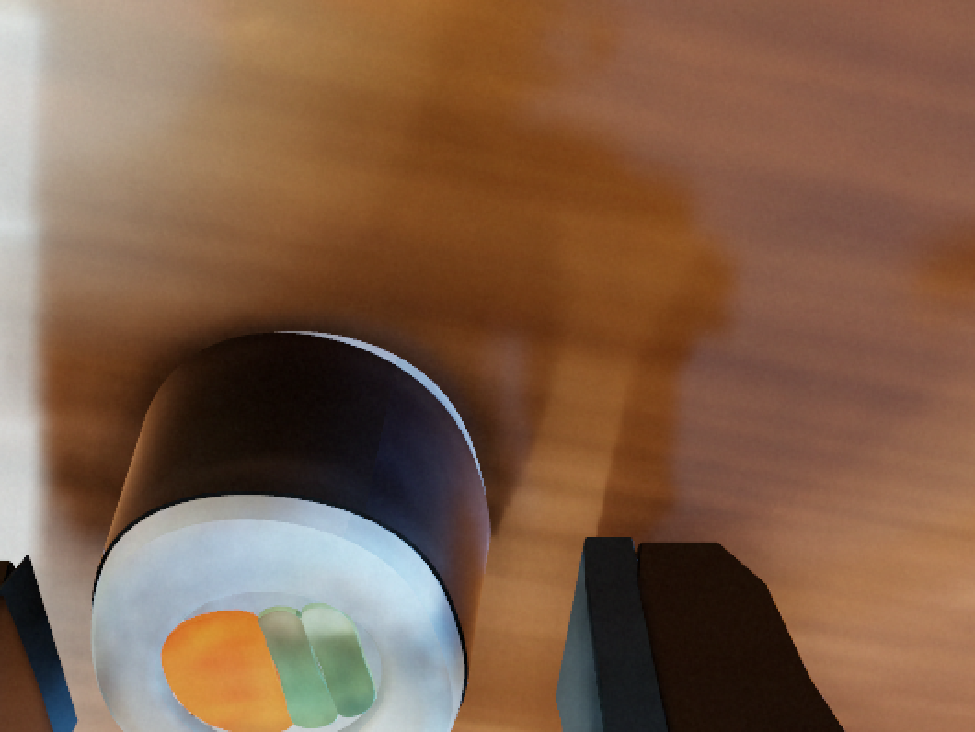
* **fingertip-to-point x=206, y=107 distance:** 4.8 centimetres.
